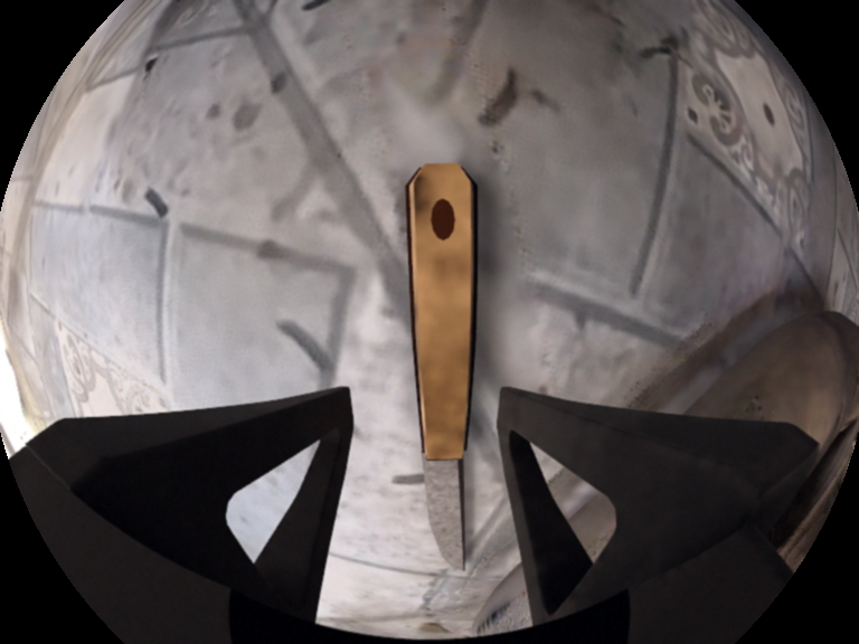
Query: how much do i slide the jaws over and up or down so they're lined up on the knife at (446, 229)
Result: 0.6 cm right and 5.1 cm up should do it.
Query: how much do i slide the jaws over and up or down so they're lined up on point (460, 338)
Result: 1.1 cm right and 1.9 cm up should do it.
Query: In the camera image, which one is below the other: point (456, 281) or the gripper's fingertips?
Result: In the camera image, the gripper's fingertips are below point (456, 281).
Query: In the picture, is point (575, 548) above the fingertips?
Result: No.
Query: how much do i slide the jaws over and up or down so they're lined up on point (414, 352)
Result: 0.4 cm left and 1.2 cm up should do it.
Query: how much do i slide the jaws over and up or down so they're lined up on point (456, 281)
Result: 0.9 cm right and 3.7 cm up should do it.
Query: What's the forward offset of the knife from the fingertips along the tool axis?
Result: About 0.8 cm along the axis.
